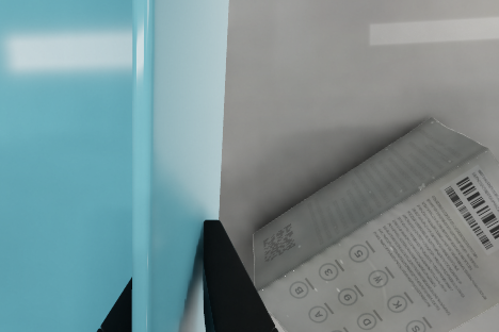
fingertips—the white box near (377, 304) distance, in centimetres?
22.7
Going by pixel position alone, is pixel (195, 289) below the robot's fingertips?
yes
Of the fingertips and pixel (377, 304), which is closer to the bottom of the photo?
pixel (377, 304)
